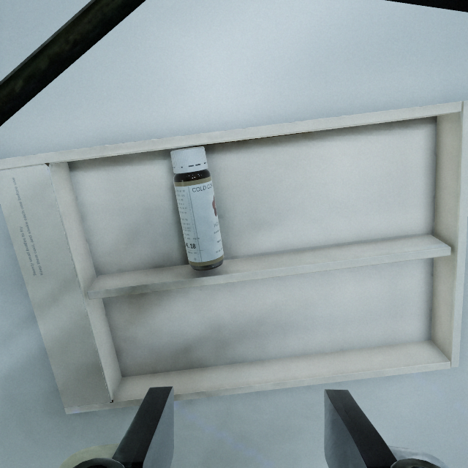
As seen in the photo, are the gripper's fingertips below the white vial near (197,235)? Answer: yes
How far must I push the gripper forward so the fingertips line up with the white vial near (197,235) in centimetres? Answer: 11.6
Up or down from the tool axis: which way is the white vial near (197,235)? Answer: up
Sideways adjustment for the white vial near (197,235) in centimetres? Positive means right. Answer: -2.8
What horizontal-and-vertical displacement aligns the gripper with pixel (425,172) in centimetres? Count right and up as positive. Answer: +12.6, +9.5
